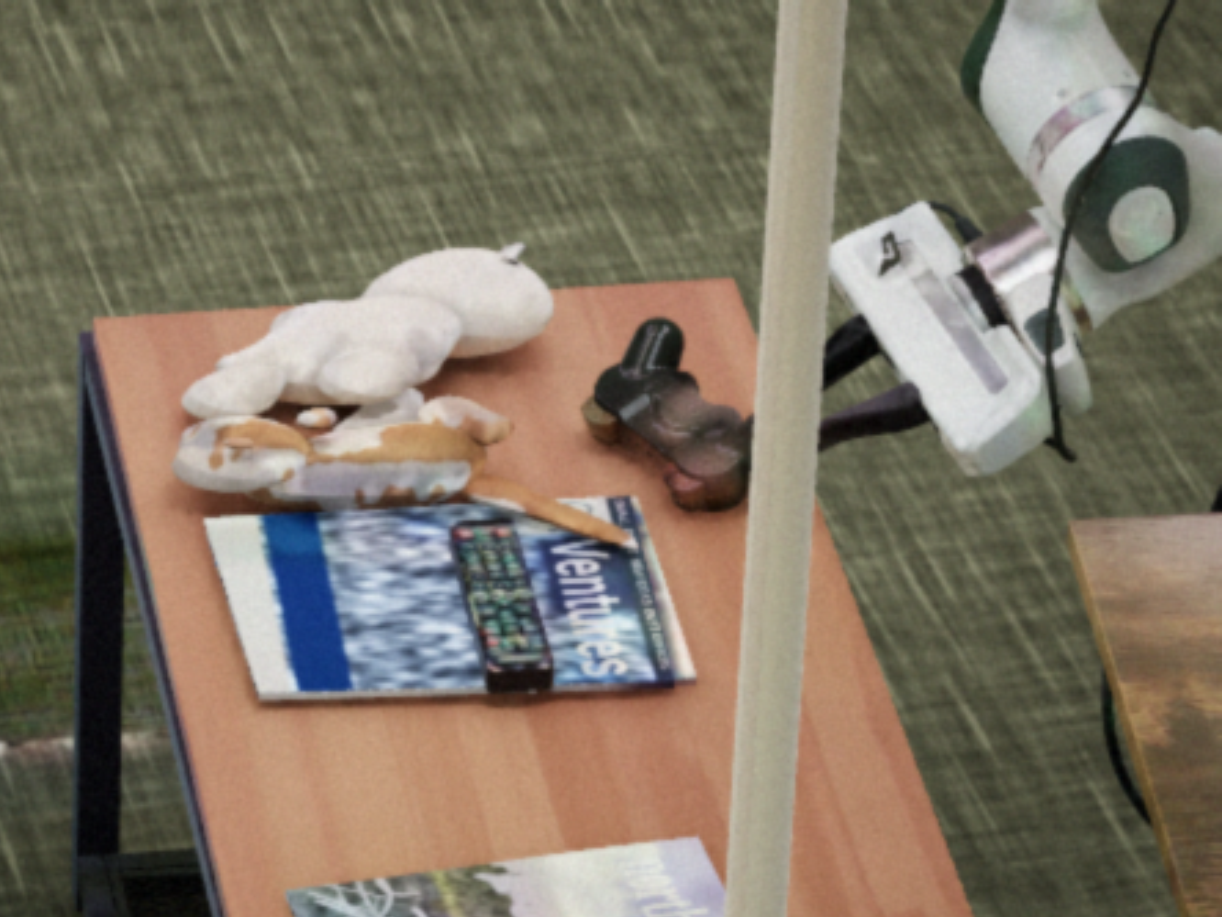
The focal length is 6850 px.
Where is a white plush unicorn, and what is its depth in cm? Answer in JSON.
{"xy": [370, 340], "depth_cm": 450.3}
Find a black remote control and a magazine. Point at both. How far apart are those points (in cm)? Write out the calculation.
Black remote control: pixel (496, 637), depth ~ 427.4 cm
Magazine: pixel (681, 662), depth ~ 429.9 cm
Difference across the image ~ 11.7 cm
Depth difference = 429.9 - 427.4 = 2.5 cm
Distance = sqrt(difference across the image**2 + depth difference**2) = sqrt(11.7**2 + 2.5**2) = 12.0 cm
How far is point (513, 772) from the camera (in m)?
4.208
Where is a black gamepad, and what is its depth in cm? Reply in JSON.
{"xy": [645, 375], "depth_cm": 449.9}
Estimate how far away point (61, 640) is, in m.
5.127
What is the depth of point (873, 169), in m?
5.727
